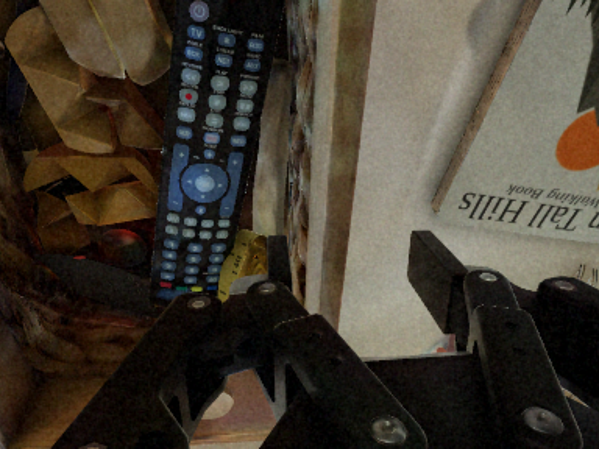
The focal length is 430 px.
- What's the as-the-crow-flies distance from the remote @ (217, 56) to the spot at pixel (31, 311)?
- 19.3cm.
- What's the as-the-crow-flies distance from the spot at pixel (571, 91) to the spot at pixel (233, 203)?
- 20.5cm.
- What's the as-the-crow-flies distance from the spot at pixel (450, 323) to the spot at pixel (184, 133)?
- 15.6cm.
- What's the as-the-crow-flies distance from the spot at pixel (226, 320) to the spot at pixel (515, 240)?
- 29.1cm.
- am i right that the spot at pixel (450, 323) is further from camera than the remote @ (217, 56)
Answer yes or no.
- No.
